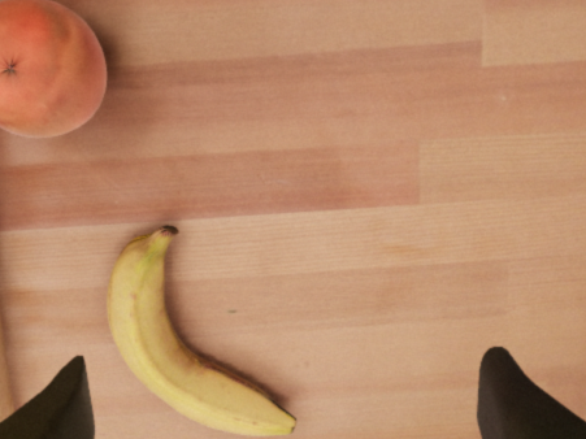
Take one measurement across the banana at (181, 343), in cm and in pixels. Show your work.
Real size ~ 14.7 cm
Opposite edges: (122, 249), (237, 433)
Apparent size = sqrt((237 - 122)**2 + (433 - 249)**2) = 217 px
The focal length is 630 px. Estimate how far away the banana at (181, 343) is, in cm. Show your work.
Depth = focal length * real size / apparent size = 630 * 14.7 / 217 = 42.7 cm
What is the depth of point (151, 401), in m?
0.46
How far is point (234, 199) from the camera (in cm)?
41.2
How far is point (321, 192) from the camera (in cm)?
41.3
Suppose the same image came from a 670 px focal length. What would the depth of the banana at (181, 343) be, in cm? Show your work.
Depth = focal length * real size / apparent size = 670 * 14.7 / 217 = 45.4 cm
